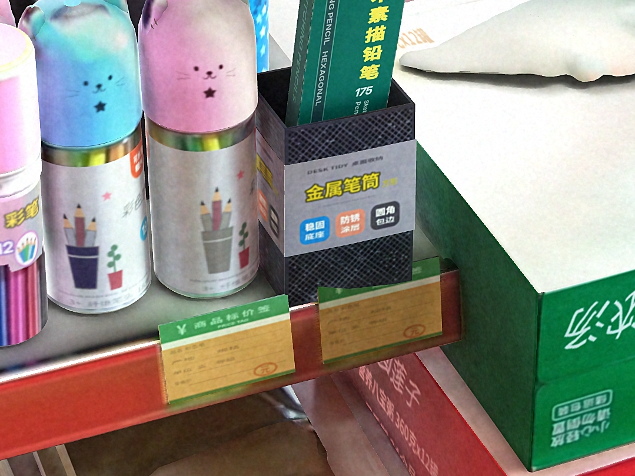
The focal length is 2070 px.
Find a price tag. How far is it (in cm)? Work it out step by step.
Position in the image: (389, 312)
Endpoints: (320, 324), (440, 294)
Apparent size = sqrt((440 - 320)**2 + (324 - 294)**2) = 124 px
Physical size ~ 7.0 cm
Distance = focal length * physical size / apparent size = 2070 * 7.0 / 124 = 116.9 cm
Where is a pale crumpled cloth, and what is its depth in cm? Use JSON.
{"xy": [556, 27], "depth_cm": 117.4}
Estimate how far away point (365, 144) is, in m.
1.043
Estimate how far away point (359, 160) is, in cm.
104.6
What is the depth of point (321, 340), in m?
1.096
